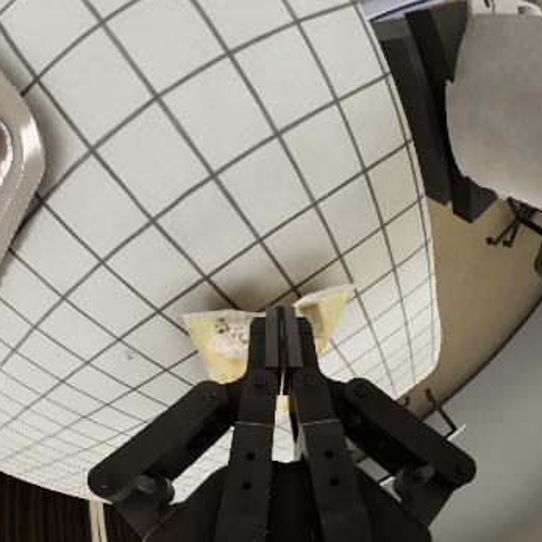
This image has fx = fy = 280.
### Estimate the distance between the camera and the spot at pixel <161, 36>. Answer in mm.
86 millimetres

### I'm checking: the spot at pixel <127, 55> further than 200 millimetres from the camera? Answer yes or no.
no

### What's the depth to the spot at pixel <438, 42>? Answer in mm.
104 millimetres

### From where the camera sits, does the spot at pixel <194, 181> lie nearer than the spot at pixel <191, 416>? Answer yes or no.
no

